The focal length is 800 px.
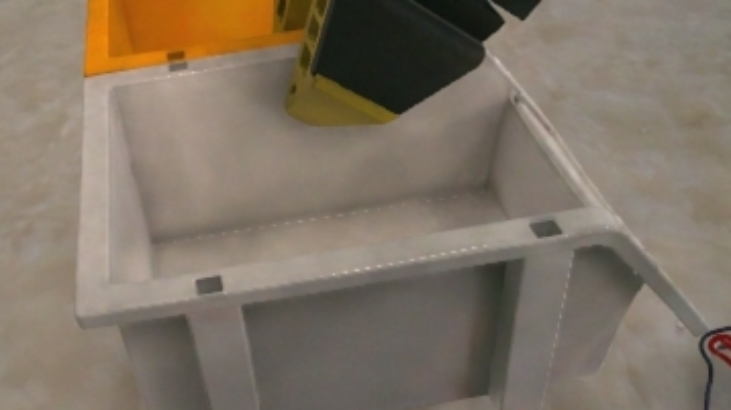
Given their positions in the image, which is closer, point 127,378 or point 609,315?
point 609,315

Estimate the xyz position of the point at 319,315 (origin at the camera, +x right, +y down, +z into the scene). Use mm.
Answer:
(-13, 31, 222)

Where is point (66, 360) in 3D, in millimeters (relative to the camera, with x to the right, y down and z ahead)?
(-141, 74, 362)

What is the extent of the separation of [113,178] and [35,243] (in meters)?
0.21

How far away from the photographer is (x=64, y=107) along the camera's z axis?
1.719ft

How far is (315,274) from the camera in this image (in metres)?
0.20

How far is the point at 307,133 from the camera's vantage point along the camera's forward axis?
0.31 meters

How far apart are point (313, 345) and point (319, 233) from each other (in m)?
0.10

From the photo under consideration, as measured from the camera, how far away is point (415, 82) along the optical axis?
0.887 feet

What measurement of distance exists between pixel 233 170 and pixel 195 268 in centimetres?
4.2

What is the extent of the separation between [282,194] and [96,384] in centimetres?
12.8

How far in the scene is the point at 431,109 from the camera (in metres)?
0.32

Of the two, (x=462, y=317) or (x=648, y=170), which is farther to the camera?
(x=648, y=170)

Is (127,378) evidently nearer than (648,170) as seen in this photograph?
Yes

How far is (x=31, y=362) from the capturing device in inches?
14.19

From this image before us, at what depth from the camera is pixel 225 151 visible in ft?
0.99

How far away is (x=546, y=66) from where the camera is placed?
565 mm
